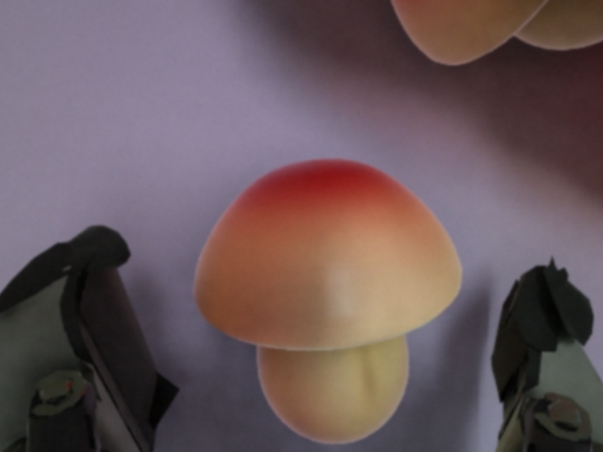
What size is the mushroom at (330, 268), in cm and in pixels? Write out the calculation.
True size: about 6.3 cm
Edges: (264, 393), (382, 172)
Size in the image = sqrt((382 - 264)^2 + (393 - 172)^2) = 251 px
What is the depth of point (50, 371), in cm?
8.0
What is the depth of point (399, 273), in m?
0.087
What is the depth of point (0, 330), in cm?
7.9
